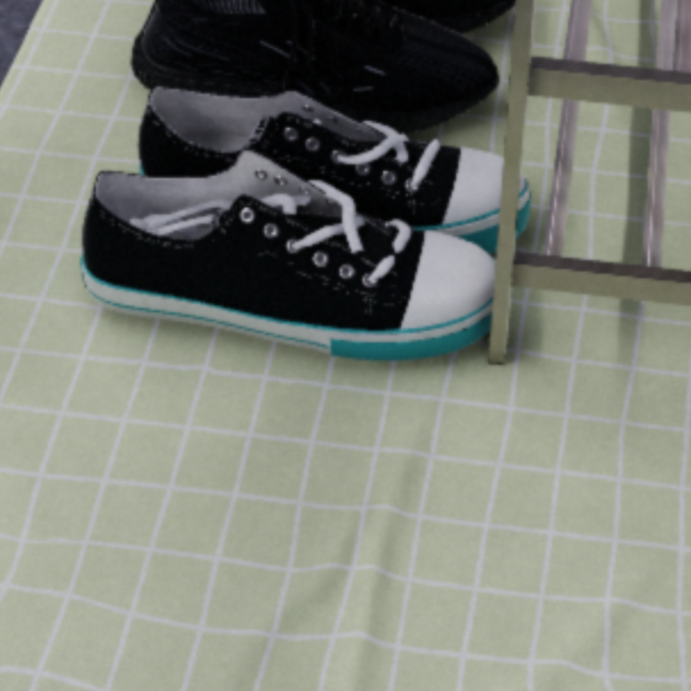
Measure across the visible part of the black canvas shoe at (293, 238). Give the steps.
Actual span ~ 10.2 cm
Edges: (273, 339), (305, 180)
Span in the image = sqrt((305 - 273)**2 + (339 - 180)**2) = 162 px
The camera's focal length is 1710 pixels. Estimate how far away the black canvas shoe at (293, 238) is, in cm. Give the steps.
Distance from the camera = focal length * actual span / span in the image = 1710 * 10.2 / 162 = 107.7 cm
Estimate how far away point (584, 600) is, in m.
0.963
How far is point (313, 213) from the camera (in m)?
1.101
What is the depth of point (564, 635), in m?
0.946
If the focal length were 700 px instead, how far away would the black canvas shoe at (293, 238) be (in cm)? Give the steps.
Distance from the camera = focal length * actual span / span in the image = 700 * 10.2 / 162 = 44.1 cm
